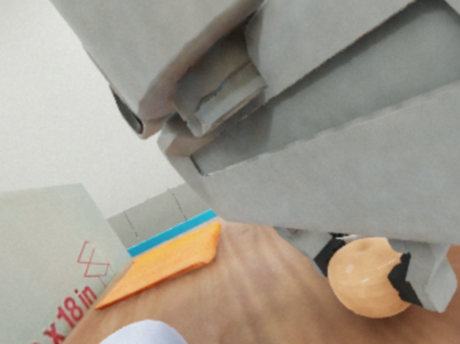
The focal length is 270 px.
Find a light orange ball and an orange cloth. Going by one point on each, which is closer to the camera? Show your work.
Light orange ball: at (380, 299), depth ≈ 11.4 cm
Orange cloth: at (159, 266), depth ≈ 34.4 cm
Depths: 11.4 < 34.4
Answer: light orange ball
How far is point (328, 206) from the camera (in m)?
0.091
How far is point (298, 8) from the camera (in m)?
0.055
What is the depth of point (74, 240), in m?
0.388
